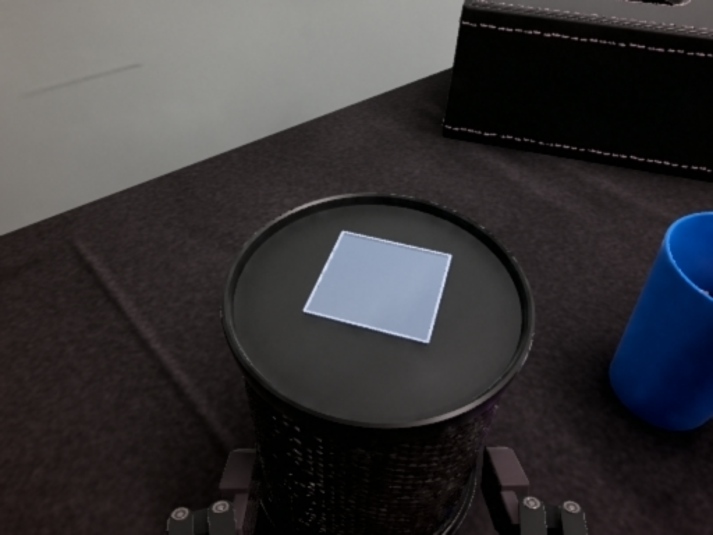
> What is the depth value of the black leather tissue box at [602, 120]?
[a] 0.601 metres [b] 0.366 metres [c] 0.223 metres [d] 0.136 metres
[b]
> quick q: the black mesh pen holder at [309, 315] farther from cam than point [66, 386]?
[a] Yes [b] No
[b]
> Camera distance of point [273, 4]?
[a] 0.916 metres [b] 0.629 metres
[b]
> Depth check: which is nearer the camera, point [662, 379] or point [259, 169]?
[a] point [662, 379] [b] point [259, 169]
[a]
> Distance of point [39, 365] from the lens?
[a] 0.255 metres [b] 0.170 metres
[a]
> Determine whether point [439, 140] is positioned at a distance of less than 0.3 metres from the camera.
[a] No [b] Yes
[a]
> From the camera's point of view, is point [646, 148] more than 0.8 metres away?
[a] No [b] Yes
[a]
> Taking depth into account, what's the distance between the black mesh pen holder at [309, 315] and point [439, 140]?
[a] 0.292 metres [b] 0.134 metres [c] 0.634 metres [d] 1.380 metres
[a]
